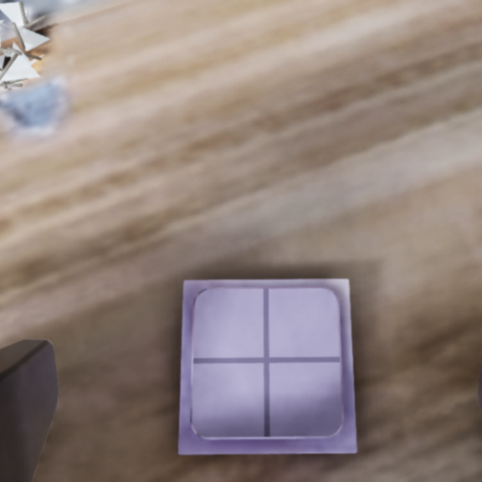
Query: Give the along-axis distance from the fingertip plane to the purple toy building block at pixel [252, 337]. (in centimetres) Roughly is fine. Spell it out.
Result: Two centimetres
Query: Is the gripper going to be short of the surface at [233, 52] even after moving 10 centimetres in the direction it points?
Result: No
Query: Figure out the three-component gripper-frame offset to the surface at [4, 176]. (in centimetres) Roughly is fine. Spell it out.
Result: Six centimetres to the left, two centimetres up, six centimetres forward
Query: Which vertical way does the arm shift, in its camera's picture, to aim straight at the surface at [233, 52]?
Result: Up
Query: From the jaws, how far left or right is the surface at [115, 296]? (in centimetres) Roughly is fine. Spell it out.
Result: Three centimetres to the left
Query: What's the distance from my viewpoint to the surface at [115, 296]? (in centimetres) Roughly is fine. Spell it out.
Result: Fourteen centimetres
